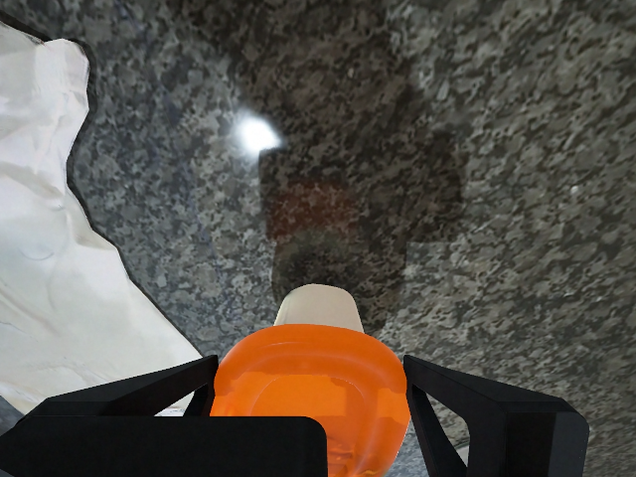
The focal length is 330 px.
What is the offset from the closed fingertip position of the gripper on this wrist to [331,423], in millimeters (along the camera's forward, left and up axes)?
(8, -10, -31)

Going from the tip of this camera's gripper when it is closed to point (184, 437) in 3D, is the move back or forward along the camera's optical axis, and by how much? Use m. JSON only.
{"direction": "back", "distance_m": 0.083}

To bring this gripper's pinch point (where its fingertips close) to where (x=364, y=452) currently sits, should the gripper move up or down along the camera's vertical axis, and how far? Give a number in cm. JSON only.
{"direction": "down", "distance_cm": 4.9}

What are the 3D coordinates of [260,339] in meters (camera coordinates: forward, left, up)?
(0.138, 0.024, -0.043)

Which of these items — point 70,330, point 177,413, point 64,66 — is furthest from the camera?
point 177,413

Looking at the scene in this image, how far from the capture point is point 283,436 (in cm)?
6.8

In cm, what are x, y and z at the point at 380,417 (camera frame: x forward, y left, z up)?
(15.7, -3.0, -8.7)

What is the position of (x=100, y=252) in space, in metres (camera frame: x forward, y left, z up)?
(0.259, 0.173, -0.011)

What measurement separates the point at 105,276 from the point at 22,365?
0.145 metres

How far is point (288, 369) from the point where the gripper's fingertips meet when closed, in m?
0.015

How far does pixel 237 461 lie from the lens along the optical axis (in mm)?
63

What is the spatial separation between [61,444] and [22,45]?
0.231 m

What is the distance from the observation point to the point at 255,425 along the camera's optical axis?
0.234 feet

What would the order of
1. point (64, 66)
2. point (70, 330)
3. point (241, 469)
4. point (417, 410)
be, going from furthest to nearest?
point (70, 330)
point (64, 66)
point (417, 410)
point (241, 469)

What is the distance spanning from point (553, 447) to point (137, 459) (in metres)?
0.092

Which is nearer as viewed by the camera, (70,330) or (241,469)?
(241,469)

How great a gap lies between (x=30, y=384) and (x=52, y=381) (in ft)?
0.078

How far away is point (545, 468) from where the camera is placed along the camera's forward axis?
7.7 cm

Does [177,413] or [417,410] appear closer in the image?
[417,410]

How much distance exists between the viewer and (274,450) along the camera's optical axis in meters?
0.065

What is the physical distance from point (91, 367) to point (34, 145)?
208 millimetres

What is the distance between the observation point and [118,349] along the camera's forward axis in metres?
0.301

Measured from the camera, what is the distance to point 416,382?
13.1cm

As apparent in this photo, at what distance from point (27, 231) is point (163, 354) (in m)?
0.148

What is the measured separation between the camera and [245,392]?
149mm

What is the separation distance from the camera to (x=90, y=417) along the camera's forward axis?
73 mm

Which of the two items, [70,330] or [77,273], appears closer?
[77,273]
